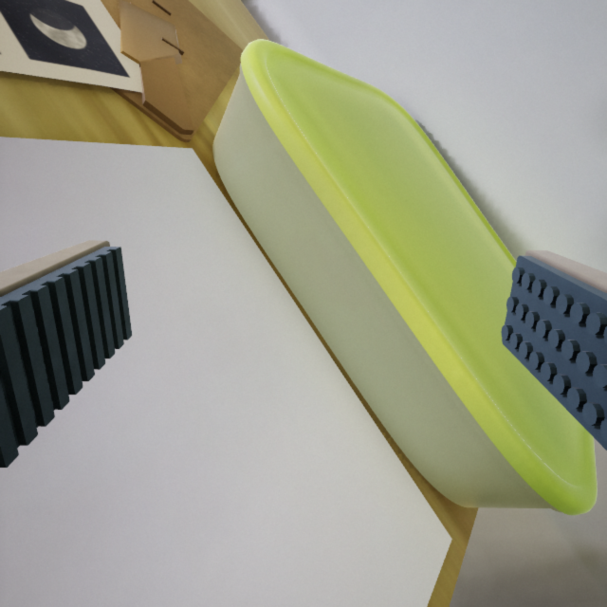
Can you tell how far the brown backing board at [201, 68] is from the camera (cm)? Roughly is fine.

36 centimeters

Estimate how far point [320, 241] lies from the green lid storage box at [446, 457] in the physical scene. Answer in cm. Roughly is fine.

15 centimeters

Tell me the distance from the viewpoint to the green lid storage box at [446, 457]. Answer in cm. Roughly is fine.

25 centimeters

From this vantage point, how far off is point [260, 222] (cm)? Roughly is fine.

28 centimeters

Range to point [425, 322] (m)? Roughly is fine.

0.23 meters

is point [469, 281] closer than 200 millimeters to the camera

no

